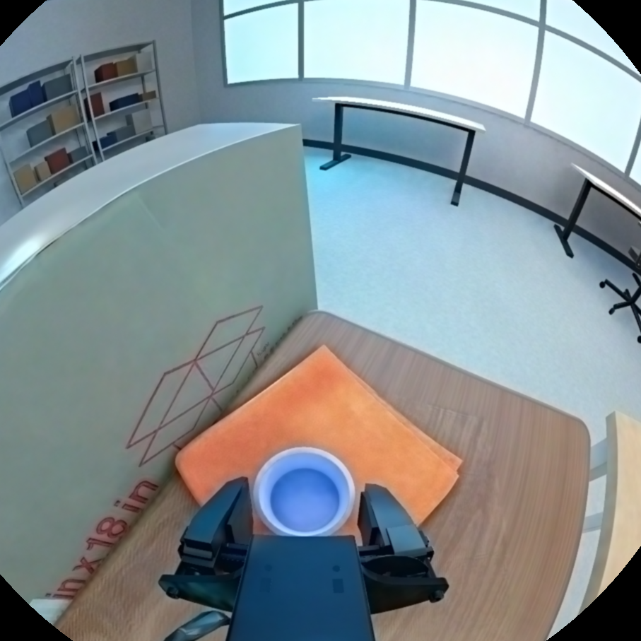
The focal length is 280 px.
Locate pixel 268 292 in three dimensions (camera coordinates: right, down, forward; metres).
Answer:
(-0.040, -0.022, 0.215)

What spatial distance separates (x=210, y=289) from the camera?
15.7 centimetres

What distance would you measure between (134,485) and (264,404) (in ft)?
0.37

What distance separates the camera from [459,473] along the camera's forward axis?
0.550 ft

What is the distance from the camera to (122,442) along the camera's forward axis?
12.2 centimetres

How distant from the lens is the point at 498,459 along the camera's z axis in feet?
0.56

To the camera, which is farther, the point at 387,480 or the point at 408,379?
the point at 408,379

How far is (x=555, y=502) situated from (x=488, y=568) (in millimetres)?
83

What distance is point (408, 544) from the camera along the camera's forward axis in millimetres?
74

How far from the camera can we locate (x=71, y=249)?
76mm

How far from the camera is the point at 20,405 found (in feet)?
0.21

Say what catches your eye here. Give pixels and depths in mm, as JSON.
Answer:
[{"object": "cup", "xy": [297, 480], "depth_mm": 159}]

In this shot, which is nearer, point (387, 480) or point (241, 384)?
point (387, 480)

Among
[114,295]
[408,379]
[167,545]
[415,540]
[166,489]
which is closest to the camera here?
[415,540]

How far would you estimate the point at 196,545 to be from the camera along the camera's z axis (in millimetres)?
69

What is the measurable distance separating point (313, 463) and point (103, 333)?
13.1 cm

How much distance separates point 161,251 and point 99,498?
0.15 meters

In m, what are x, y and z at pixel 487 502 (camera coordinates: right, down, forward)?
(0.123, 0.134, 0.150)
